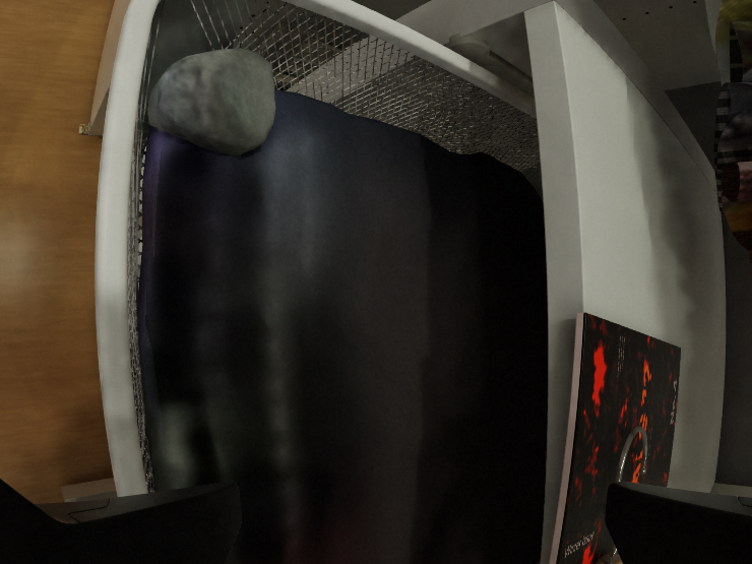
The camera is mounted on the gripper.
Question: What distance is the spot at (586, 544) from the robot's fingertips?
a. 14.2 centimeters
b. 8.6 centimeters
Answer: a

Question: how far till the fingertips are even with the spot at (222, 418)
a. 9.1 centimeters
b. 4.4 centimeters
Answer: a

Question: Would the spot at (346, 516) remain out ahead of the end effector after it moves 30 centimeters forward?
a. Yes
b. No
Answer: b

